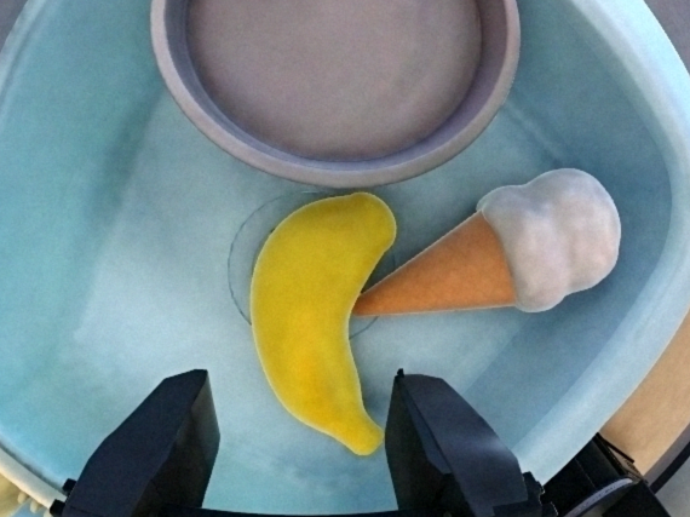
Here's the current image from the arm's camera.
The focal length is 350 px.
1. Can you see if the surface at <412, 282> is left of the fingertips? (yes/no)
No
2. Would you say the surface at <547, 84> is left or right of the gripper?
right
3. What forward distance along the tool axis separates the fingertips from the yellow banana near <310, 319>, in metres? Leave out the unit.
0.012
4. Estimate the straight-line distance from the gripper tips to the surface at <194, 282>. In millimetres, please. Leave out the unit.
62
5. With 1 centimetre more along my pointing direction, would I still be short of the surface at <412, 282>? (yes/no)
Yes
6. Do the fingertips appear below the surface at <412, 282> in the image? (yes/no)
Yes
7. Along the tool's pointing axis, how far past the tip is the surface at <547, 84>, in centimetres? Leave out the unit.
1.9
